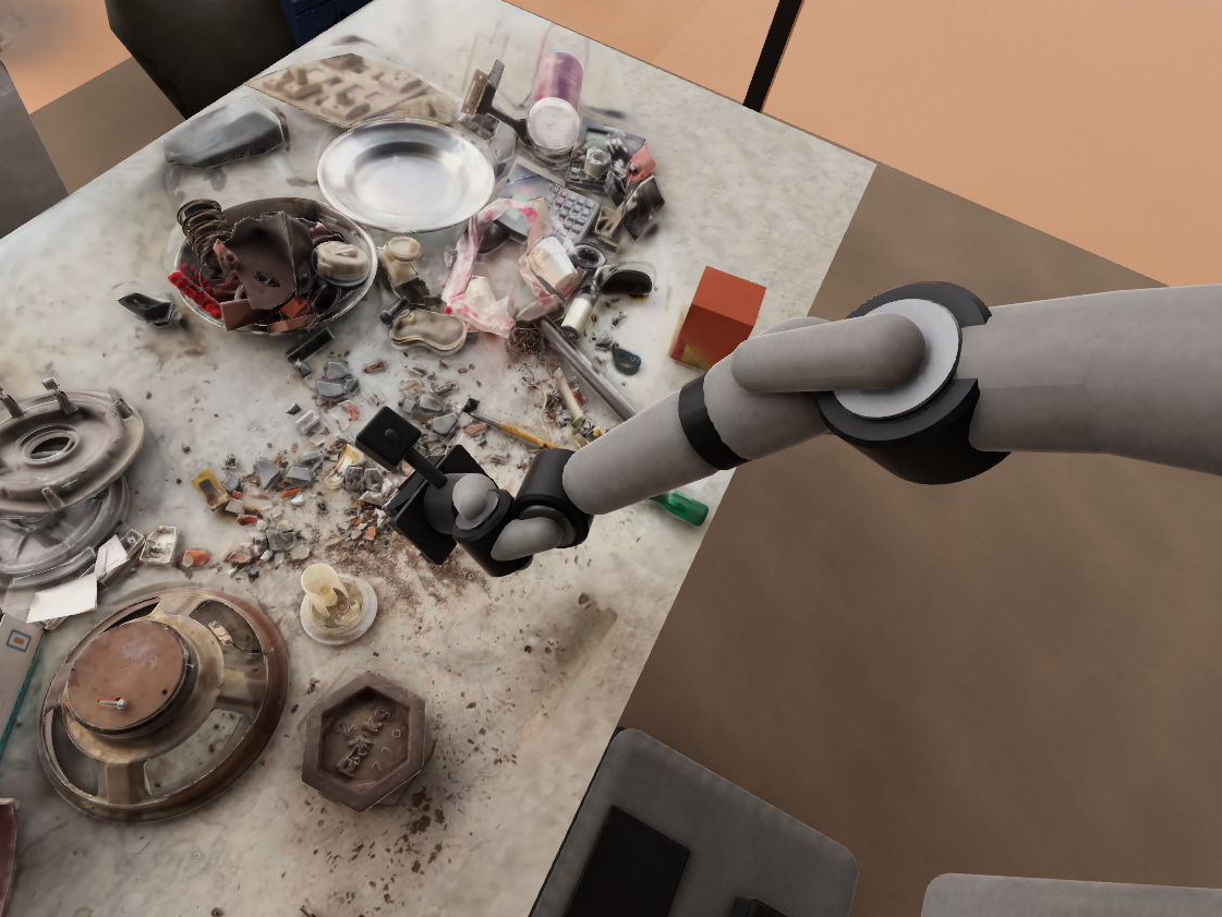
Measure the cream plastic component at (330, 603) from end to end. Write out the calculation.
True size: about 7.3 cm
Opposite edges: (301, 602), (377, 605)
Size in pixels = sqrt((377 - 301)^2 + (605 - 602)^2) = 76 px
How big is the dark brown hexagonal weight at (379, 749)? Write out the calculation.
True size: about 11.2 cm
Opposite edges: (308, 710), (419, 771)
Size in pixels = sqrt((419 - 308)^2 + (771 - 710)^2) = 127 px
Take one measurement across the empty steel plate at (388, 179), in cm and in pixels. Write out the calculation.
True size: about 24.5 cm
Opposite edges: (317, 176), (493, 176)
Size in pixels = 493 - 317 = 176 px
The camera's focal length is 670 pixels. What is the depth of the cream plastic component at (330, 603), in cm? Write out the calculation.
Depth = focal length * true size / size in pixels = 670 * 7.3 / 76 = 64.4 cm
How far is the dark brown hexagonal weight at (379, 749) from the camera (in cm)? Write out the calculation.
Depth = focal length * true size / size in pixels = 670 * 11.2 / 127 = 59.1 cm
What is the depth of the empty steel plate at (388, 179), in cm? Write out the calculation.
Depth = focal length * true size / size in pixels = 670 * 24.5 / 176 = 93.3 cm
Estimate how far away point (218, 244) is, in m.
0.794
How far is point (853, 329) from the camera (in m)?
0.314
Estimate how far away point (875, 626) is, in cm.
156.8
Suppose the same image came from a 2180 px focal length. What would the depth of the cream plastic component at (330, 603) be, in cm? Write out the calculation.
Depth = focal length * true size / size in pixels = 2180 * 7.3 / 76 = 209.4 cm
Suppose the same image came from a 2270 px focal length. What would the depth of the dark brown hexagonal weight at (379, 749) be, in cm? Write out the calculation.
Depth = focal length * true size / size in pixels = 2270 * 11.2 / 127 = 200.2 cm
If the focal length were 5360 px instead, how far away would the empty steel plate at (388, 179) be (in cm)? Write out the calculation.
Depth = focal length * true size / size in pixels = 5360 * 24.5 / 176 = 746.1 cm
